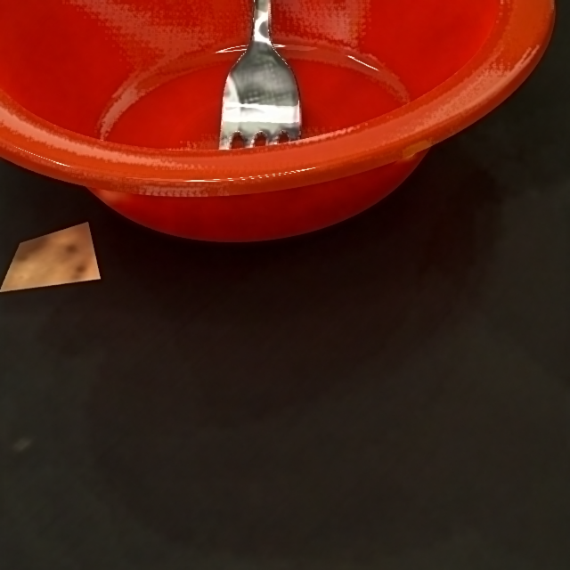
> depth from camera for point column 33, row 293
In m, please. Leave out the unit.
0.371
> Distance of the silver utensil at column 268, row 96 from the lens (m)? Leave out the unit.
0.413
> closer to camera: point column 215, row 126 or point column 53, row 175?
point column 53, row 175
> Estimate how far from the lens point column 43, row 544 is. In m, please. Leave out the unit.
0.304
